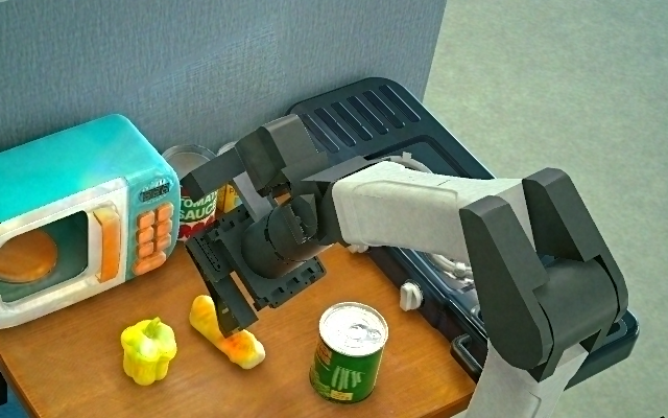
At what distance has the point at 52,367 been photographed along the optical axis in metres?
1.491

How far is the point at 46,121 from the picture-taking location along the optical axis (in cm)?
153.1

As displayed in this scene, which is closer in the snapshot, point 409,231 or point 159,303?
point 409,231

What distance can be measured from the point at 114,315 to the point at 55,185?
0.168m

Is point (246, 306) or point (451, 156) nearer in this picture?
point (246, 306)

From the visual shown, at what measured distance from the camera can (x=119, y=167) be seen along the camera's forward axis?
1.483 m

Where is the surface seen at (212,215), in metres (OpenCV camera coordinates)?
(-0.133, 0.007, 1.636)

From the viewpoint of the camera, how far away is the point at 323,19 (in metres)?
1.700

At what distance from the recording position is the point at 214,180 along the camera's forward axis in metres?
1.373

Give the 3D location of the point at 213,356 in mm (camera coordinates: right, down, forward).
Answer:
(-123, 151, 1529)

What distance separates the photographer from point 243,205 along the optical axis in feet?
4.672

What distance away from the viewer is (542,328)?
105.7 centimetres

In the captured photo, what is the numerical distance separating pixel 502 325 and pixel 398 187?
157mm

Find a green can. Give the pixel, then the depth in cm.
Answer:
[349, 352], 145.9 cm

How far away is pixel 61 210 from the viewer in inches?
56.57

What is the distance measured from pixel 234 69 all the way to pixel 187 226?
0.606 feet

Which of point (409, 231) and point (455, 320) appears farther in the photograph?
point (455, 320)

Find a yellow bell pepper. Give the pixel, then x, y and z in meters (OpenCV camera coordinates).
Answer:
[157,344], at (-0.172, 0.132, 1.460)

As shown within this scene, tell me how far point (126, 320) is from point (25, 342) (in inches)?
4.17
